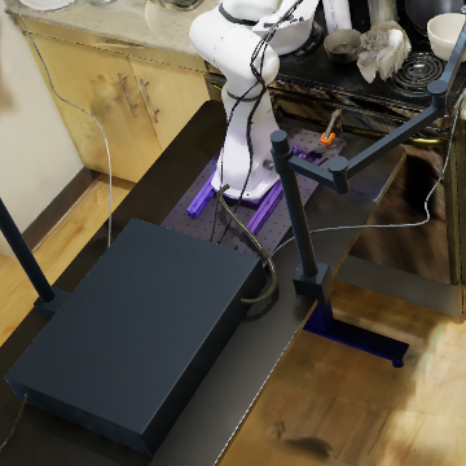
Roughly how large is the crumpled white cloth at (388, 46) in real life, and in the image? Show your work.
Physical size ≈ 16.8 cm
Edge pixels: (358, 67), (407, 34)
Size in the image = √((407 - 358)² + (67 - 34)²) = 59 px
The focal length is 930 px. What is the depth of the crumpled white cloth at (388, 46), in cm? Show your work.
Distance = focal length × physical size / size in the image = 930 × 16.8 / 59 = 264.8 cm
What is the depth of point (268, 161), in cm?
225.7
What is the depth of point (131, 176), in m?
3.566
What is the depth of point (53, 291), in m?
2.156
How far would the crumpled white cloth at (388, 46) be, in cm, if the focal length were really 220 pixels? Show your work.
Distance = focal length × physical size / size in the image = 220 × 16.8 / 59 = 62.6 cm
